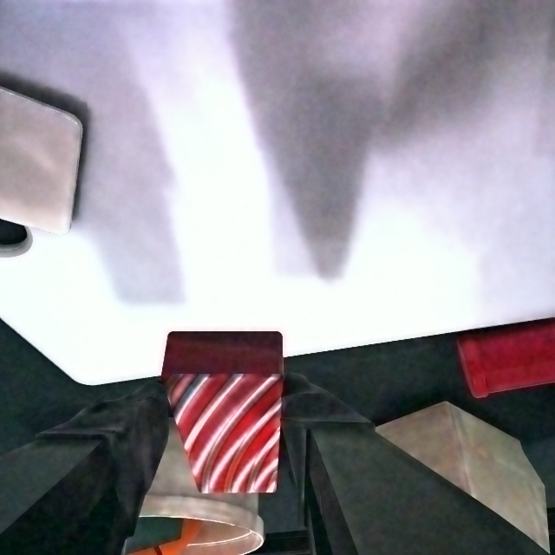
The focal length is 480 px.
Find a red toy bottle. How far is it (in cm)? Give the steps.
Location: (515, 365)
Edges: (505, 328), (516, 388)
Apparent size = √((516 - 505)² + (388 - 328)²) = 61 px
Actual size ≈ 2.6 cm
Depth = focal length · actual size / apparent size = 480 · 2.6 / 61 = 20.5 cm
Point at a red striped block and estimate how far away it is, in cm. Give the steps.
Location: (220, 401)
Edges: (172, 412), (280, 412)
Apparent size = 280 - 172 = 108 px
Actual size ≈ 2.4 cm
Depth = focal length · actual size / apparent size = 480 · 2.4 / 108 = 10.7 cm
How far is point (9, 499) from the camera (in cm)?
6.0
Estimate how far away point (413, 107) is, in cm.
12.8
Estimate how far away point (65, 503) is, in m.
0.067
